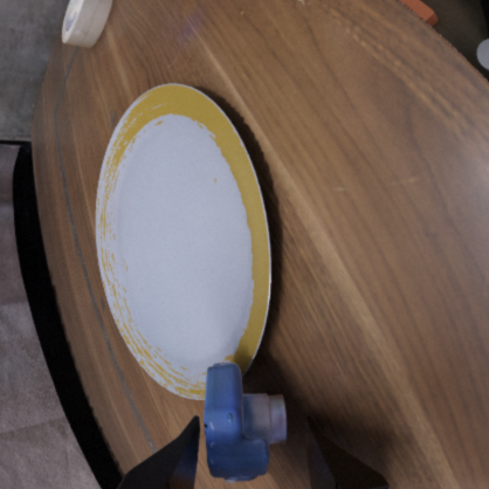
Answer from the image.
How far forward until the jaws are level with the plate at (191, 321) in cm? A rough figure will do.

7 centimeters.

The plate at (191, 321) sideways from the fingers: how far in cm? A rough figure will do.

Left: 5 centimeters.

The spot at pixel (176, 395) — how far ahead of the fingertips along the approach axis in cm? A rough figure will do.

11 centimeters.

Estimate the sideways and vertical offset of the spot at pixel (224, 35) from the gripper's line of sight. (in cm) A rough figure will do.

Left: 2 centimeters, up: 26 centimeters.

What forward advance puts the fingertips level with the spot at pixel (219, 276) in cm? A rough figure will do.

4 centimeters.

Does the end effector have to travel left to line up with the spot at pixel (219, 276)?

Yes.

Based on the wrist camera, what up or down move of the end effector aligns it with the plate at (191, 321) in cm? A rough figure will do.

Up: 5 centimeters.

